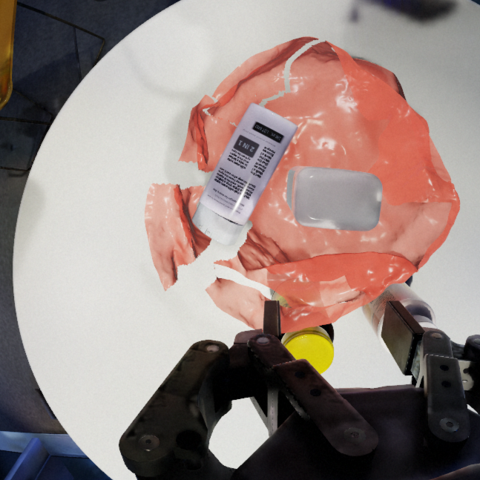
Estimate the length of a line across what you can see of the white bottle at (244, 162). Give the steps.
Real size ≈ 4.5 cm
Opposite edges: (223, 151), (271, 177)
Size in pixels = √((271 − 223)² + (177 − 151)²) = 55 px
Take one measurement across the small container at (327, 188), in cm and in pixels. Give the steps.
Real size ≈ 4.0 cm
Opposite edges: (330, 229), (336, 168)
Size in pixels = √((336 − 330)² + (229 − 168)²) = 61 px
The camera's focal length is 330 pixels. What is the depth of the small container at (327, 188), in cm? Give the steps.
Depth = focal length × real size / size in pixels = 330 × 4.0 / 61 = 21.6 cm
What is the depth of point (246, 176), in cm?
25.9
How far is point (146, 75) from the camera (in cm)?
25.7
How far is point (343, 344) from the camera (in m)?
0.36
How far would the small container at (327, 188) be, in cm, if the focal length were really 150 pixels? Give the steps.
Depth = focal length × real size / size in pixels = 150 × 4.0 / 61 = 9.8 cm
